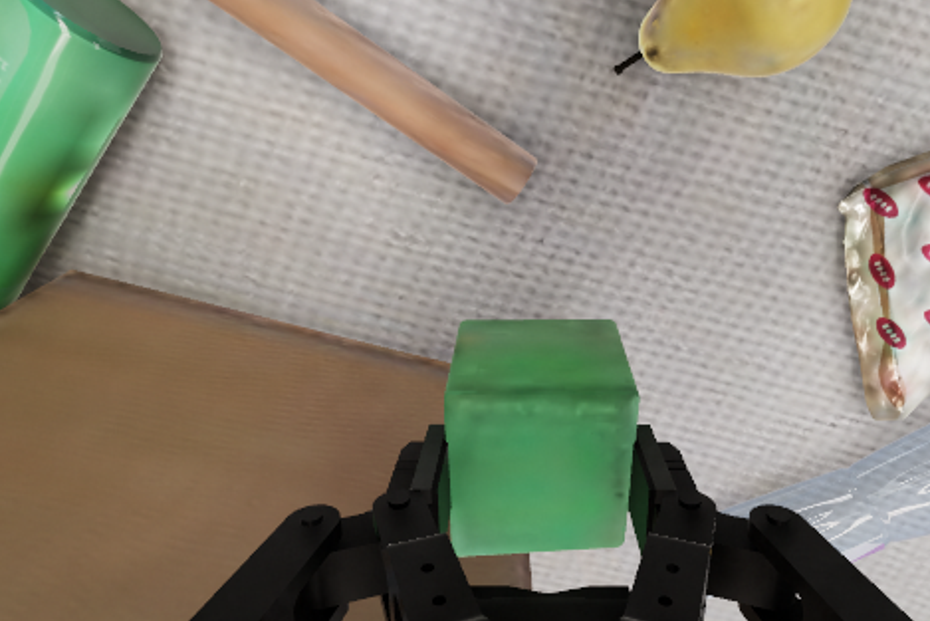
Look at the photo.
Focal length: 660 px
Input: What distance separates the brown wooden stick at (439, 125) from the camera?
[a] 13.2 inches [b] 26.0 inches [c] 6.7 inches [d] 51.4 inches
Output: [a]
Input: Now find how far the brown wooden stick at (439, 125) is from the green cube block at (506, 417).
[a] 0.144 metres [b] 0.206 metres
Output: [b]
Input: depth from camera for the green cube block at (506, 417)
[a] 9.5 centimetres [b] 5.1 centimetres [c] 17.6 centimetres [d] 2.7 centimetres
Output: [c]
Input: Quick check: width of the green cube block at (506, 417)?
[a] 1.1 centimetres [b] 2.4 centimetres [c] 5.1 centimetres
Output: [c]
